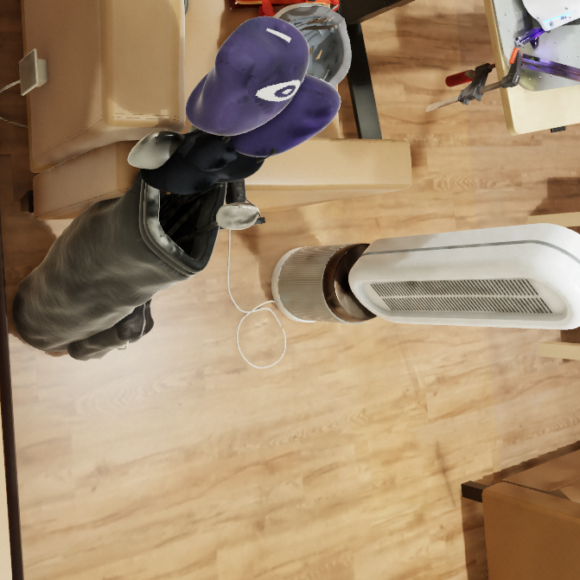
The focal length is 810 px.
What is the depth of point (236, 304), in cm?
228.0
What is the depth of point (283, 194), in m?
1.702
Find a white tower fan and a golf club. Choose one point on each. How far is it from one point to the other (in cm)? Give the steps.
White tower fan: pixel (462, 268), depth ≈ 172.6 cm
Golf club: pixel (226, 105), depth ≈ 115.0 cm
Difference in the image plane ≈ 50.5 cm
Depth difference = 172.6 - 115.0 = 57.6 cm
Total distance = √(difference in the image plane² + depth difference²) = √(50.5² + 57.6²) = 76.6 cm
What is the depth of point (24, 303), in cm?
184.8
